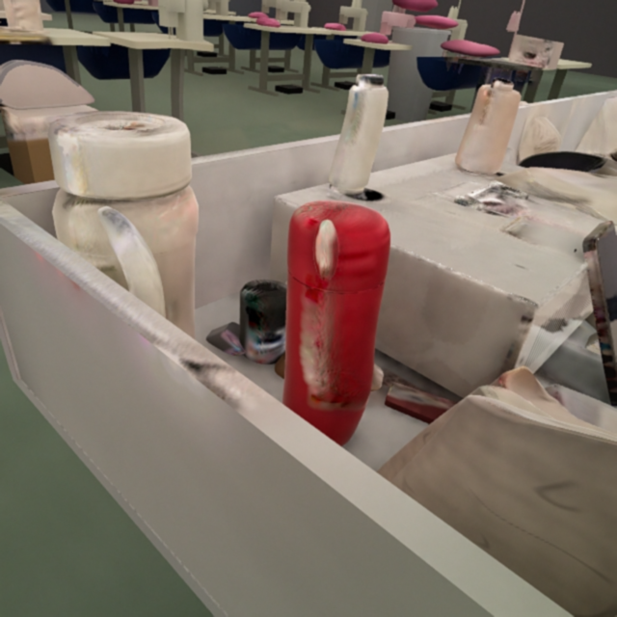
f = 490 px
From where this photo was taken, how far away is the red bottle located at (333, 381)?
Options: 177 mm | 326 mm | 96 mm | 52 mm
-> 326 mm
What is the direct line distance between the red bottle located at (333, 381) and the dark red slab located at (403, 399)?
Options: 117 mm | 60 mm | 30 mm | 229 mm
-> 117 mm
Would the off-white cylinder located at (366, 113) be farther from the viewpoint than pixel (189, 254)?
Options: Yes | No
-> Yes
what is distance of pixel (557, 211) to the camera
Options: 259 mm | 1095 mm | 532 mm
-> 532 mm
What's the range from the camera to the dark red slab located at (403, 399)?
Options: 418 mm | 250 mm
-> 418 mm
